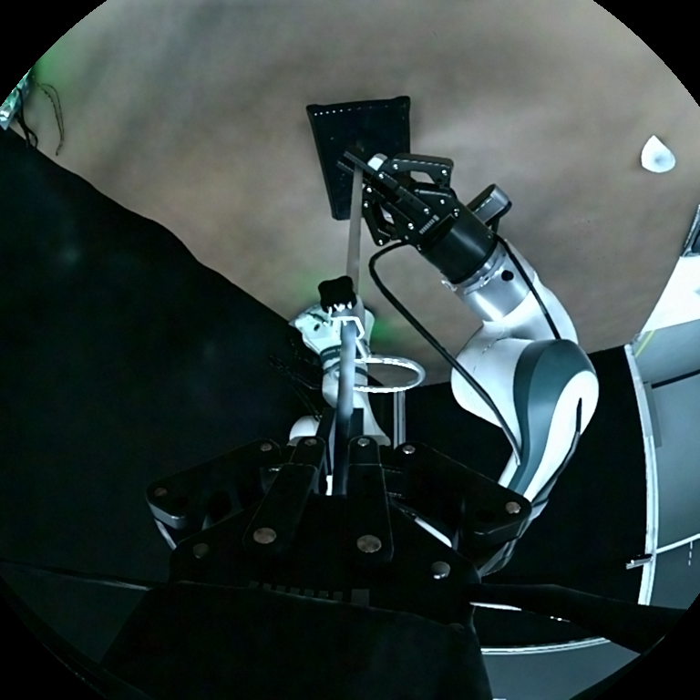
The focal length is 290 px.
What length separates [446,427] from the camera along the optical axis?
4.025 ft

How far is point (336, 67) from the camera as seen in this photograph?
26.0cm

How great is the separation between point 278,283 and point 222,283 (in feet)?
0.47

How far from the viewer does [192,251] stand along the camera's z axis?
591 mm

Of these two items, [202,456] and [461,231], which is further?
[202,456]

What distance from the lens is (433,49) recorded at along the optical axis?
0.731ft

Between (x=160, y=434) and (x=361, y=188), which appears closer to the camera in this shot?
(x=361, y=188)

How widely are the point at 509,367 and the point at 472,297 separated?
87 mm

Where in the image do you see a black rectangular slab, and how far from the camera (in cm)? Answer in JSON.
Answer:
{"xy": [375, 121], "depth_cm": 29.6}

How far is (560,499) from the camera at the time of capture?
82.5 centimetres

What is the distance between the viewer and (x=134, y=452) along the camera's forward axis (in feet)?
1.39

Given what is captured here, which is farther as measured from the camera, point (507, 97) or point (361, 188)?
point (507, 97)

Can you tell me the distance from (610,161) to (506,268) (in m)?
0.40

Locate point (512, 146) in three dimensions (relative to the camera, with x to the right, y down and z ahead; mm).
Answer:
(257, -322, 335)

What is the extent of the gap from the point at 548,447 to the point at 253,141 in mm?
546

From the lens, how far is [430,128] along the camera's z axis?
0.34m

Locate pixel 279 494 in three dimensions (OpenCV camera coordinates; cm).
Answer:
(-2.1, 4.2, 7.7)

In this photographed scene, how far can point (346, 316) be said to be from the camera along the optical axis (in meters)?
0.16
